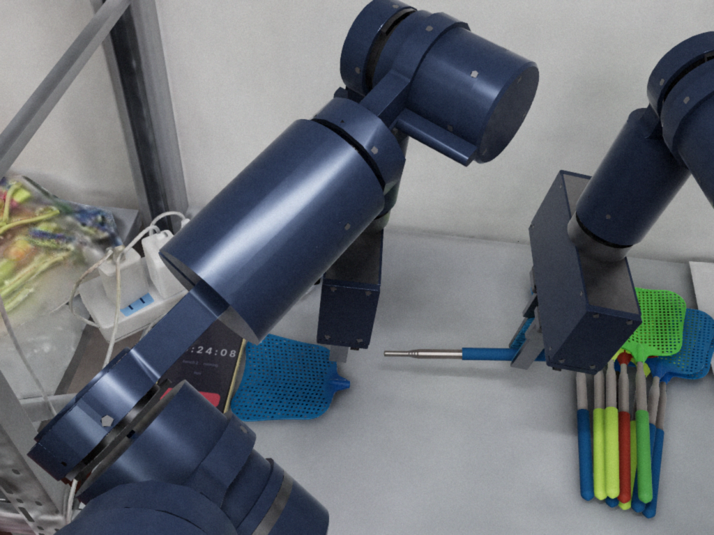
### How distant is the green fly swatter seen at x=645, y=476 from the red fly swatter seen at x=623, y=475? Answer in a sentence.
It comes to 0.018 m.

### What's the 3D distance the point at x=431, y=369 to the yellow-green fly swatter seen at x=611, y=430? Answer in a sentence.
They're about 0.187 m apart.

### How far back from the lens is the green fly swatter seen at x=645, y=476? Tell me briefly.
About 0.615 m.

### Where along the depth axis is the red fly swatter seen at x=623, y=475, counting from the camera? Answer in a sentence.
The camera is 0.621 m from the red fly swatter seen at x=623, y=475.

### If you measured straight from the blue fly swatter seen at x=657, y=370 to the point at x=259, y=451 with a ruler, what would you get? Tell me briefly.
Around 0.424 m.

### How much is the distance from the point at x=443, y=350 to the silver metal telescoping rod seen at x=432, y=353? Tell me briefly.
roughly 0.011 m

### What depth would a depth sensor at the camera report for the silver metal telescoping rod seen at x=432, y=353? Tell me briefly.
About 0.664 m from the camera.

